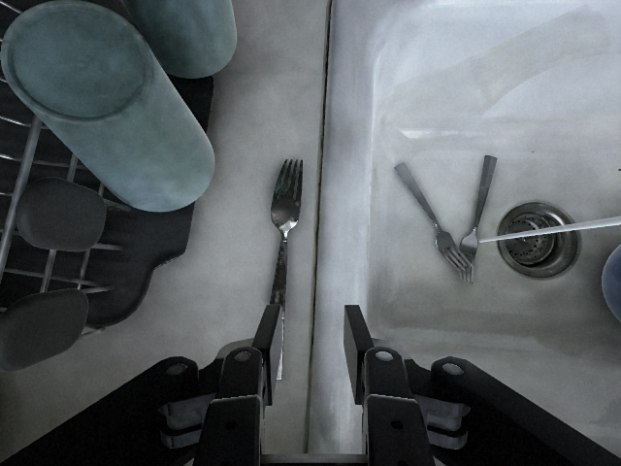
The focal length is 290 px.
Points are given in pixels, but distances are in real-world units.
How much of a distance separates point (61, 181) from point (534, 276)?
543 mm

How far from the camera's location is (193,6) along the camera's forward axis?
0.195 meters

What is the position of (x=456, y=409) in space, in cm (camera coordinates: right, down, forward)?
(4.0, 4.8, 7.9)

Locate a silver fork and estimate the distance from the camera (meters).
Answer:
(289,214), 0.250 meters

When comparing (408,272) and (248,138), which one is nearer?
(248,138)

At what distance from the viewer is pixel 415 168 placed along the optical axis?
45.6 centimetres

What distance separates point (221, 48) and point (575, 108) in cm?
47.1

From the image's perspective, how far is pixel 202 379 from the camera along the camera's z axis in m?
0.087

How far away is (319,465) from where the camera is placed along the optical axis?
0.193 feet

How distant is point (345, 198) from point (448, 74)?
23.9 cm

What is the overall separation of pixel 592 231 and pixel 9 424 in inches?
28.84

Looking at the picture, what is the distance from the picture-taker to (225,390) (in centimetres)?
7.4

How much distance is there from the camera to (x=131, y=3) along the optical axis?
0.645ft

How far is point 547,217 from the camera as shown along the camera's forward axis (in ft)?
1.449

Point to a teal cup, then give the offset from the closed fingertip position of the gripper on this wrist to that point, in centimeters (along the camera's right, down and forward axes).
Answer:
(140, 161), offset (-9.4, -8.2, 2.3)

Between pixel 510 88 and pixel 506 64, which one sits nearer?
pixel 506 64

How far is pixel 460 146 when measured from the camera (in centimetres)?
45.4

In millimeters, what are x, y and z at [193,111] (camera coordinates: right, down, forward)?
(-108, -113, 267)

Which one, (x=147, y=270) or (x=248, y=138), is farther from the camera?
(x=248, y=138)
